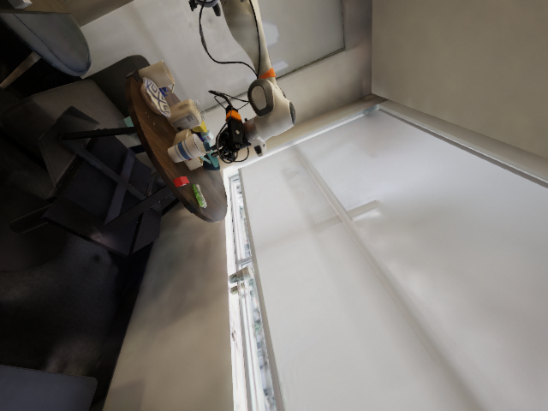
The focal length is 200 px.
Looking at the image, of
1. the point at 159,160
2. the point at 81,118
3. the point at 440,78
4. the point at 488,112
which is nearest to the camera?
the point at 159,160

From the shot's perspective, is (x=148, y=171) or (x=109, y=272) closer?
(x=148, y=171)

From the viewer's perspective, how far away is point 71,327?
1161mm

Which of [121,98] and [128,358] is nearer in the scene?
[128,358]

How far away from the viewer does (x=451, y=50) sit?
1.472 meters

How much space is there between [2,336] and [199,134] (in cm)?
133.9

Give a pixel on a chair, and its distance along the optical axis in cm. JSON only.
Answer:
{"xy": [46, 38], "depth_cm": 123.1}

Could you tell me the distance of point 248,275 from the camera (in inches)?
51.59

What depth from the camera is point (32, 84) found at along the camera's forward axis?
150.6 centimetres

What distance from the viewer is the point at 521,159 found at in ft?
4.086

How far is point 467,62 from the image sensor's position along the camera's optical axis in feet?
4.617

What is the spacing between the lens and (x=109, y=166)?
102.5 centimetres

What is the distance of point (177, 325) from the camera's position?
1.219 m

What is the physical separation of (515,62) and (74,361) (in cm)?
305.5

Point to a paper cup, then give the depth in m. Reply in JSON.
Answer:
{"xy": [178, 152], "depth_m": 0.762}

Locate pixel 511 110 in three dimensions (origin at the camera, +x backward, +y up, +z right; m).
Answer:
(-1.273, 0.609, 1.515)

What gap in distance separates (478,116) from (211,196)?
6.503 ft

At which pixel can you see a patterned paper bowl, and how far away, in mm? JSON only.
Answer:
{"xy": [161, 107], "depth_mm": 841}

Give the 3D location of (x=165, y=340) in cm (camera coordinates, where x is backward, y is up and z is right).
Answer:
(-118.0, -79.8, -64.1)

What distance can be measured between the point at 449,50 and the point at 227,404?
8.551ft
